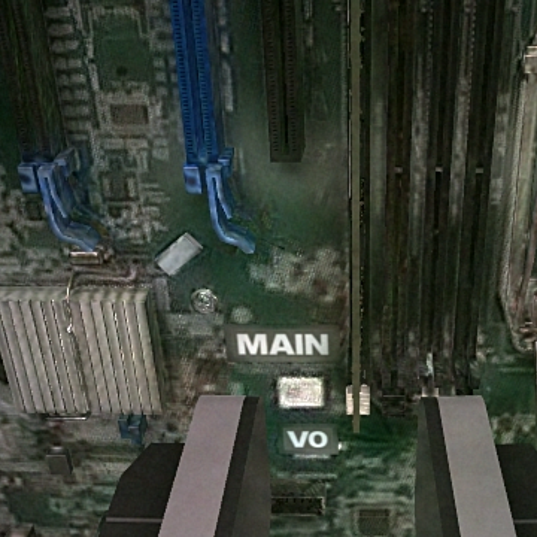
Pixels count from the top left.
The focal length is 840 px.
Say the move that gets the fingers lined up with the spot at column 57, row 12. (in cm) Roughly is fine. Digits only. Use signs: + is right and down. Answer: -7, -2
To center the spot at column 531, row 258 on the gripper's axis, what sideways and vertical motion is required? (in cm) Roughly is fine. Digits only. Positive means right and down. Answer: 4, 3
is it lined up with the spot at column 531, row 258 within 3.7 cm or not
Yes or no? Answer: no
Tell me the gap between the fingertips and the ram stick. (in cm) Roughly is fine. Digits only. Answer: 10
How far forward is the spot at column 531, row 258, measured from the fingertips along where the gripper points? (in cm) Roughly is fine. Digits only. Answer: 11
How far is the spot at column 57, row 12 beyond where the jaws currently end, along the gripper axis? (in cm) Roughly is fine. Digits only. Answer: 13
